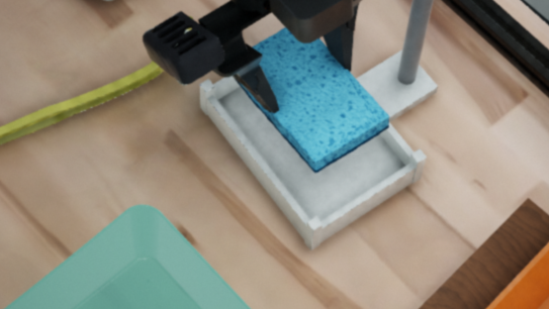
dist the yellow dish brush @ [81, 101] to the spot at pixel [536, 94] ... 335 mm
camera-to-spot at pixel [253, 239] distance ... 1081 mm
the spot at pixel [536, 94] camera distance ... 1138 mm
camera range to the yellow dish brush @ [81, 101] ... 1103 mm
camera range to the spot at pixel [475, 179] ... 1106 mm
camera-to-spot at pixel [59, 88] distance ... 1129 mm
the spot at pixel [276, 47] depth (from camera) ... 1071 mm
